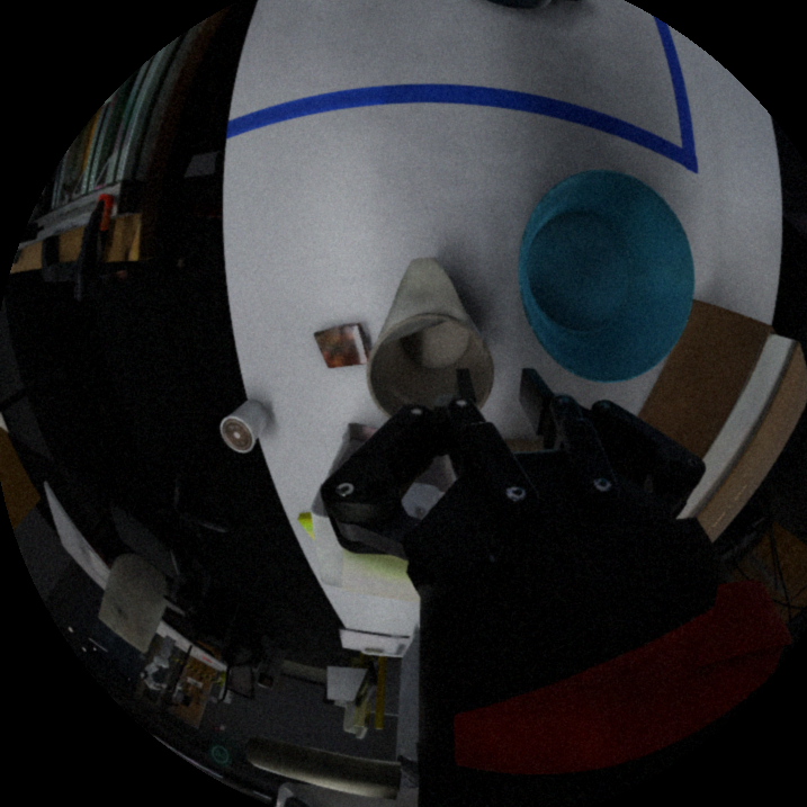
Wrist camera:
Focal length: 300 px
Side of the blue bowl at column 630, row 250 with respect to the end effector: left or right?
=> right
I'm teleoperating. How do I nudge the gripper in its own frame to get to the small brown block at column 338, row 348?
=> 0.125 meters to the left / 0.015 meters down / 0.109 meters forward
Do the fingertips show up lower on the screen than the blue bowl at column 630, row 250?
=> yes
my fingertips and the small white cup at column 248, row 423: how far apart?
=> approx. 0.259 meters
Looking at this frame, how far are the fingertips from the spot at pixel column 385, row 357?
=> approx. 0.094 meters
